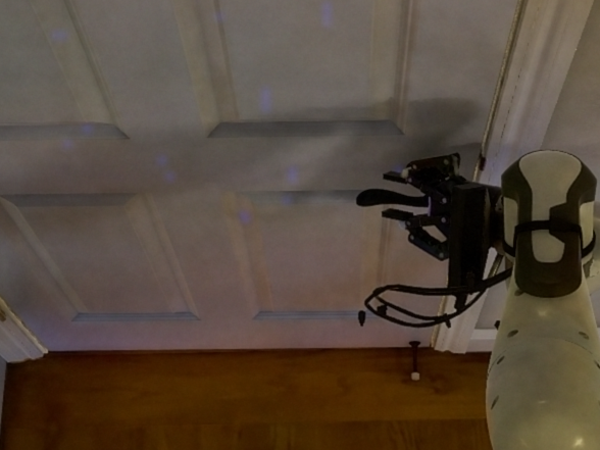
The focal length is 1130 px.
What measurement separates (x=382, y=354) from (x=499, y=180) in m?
0.88

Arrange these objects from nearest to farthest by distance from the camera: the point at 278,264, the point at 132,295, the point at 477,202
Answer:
the point at 477,202 → the point at 278,264 → the point at 132,295

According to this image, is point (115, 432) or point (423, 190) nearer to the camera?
point (423, 190)

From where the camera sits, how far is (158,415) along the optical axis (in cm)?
233.9

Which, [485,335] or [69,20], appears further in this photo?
[485,335]

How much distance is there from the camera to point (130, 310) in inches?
83.73

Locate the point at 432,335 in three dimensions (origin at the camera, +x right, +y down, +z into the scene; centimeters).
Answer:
(26.7, 22.2, 228.2)

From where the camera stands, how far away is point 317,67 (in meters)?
1.28

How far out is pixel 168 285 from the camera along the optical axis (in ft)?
6.58

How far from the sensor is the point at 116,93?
133.4 cm

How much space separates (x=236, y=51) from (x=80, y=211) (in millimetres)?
528

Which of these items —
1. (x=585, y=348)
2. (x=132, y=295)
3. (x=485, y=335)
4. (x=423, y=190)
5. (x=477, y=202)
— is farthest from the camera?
(x=485, y=335)

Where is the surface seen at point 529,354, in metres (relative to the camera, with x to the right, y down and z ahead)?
(0.200, 0.113, 0.990)

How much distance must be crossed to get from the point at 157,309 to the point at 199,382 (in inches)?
11.82

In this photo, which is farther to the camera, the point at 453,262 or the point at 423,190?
the point at 423,190

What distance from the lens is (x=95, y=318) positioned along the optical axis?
2.19m

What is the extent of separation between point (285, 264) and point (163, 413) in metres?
0.61

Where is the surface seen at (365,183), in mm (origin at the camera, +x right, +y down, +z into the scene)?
(92, -58, 1576)

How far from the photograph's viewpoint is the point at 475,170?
5.051 ft

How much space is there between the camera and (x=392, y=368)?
2.36 m

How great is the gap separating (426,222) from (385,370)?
3.178 feet

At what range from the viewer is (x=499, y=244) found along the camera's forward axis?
1352mm

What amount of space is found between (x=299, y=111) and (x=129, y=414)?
115.5cm
